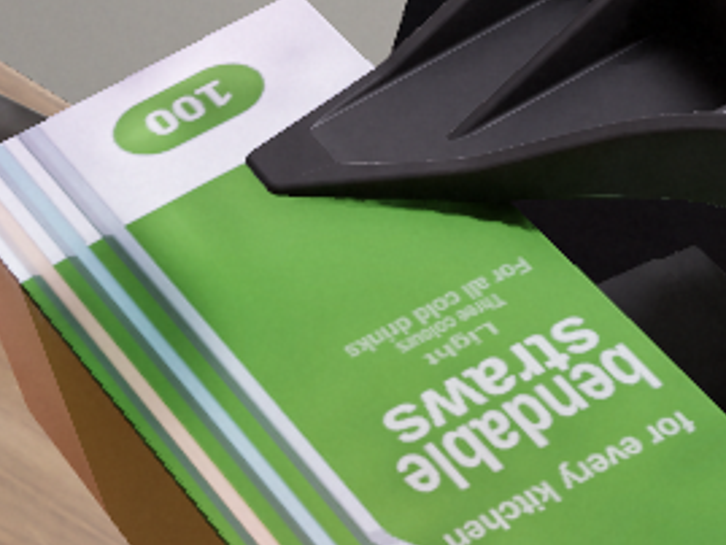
What's the camera depth reading for the point at 651,14?

65.8 centimeters.

Say how far the point at 554,90 is from the point at 20,489.

20.4 centimeters.

What's the distance to the point at 533,68 from the camera position?

65.3 centimeters.

closer one? the point at 678,511 / the point at 646,254

The point at 678,511.

Need depth of the point at 322,214 from the camera.

65.3 centimeters.

If I'm looking through this camera, how far away is the point at 20,489?

81.5 centimeters.

The point at 533,68 to the point at 322,214, how far?

4.2 centimeters.

